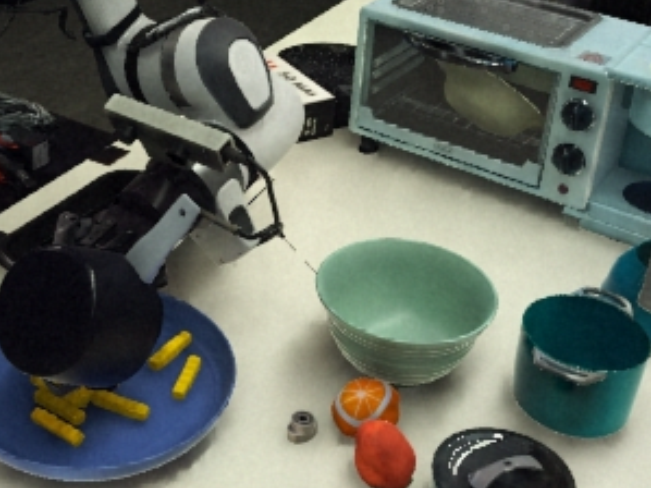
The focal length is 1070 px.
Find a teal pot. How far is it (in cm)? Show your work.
Location: (586, 375)
Endpoints: (516, 345), (642, 376)
Size in the image = √((642 - 516)² + (376 - 345)²) = 130 px
Actual size ≈ 10.8 cm
Depth = focal length · actual size / size in the image = 1070 · 10.8 / 130 = 88.9 cm
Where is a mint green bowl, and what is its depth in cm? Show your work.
Location: (440, 308)
Endpoints: (346, 246), (461, 361)
Size in the image = √((461 - 346)² + (361 - 246)²) = 163 px
Actual size ≈ 16.0 cm
Depth = focal length · actual size / size in the image = 1070 · 16.0 / 163 = 105.0 cm
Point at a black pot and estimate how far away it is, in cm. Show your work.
Location: (57, 314)
Endpoints: (88, 246), (134, 374)
Size in the image = √((134 - 88)² + (374 - 246)²) = 136 px
Actual size ≈ 11.1 cm
Depth = focal length · actual size / size in the image = 1070 · 11.1 / 136 = 87.3 cm
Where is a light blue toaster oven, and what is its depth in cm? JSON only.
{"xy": [569, 142], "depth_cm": 121.8}
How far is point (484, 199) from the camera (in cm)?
131.3
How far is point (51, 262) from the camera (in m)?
0.834
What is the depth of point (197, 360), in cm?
97.5
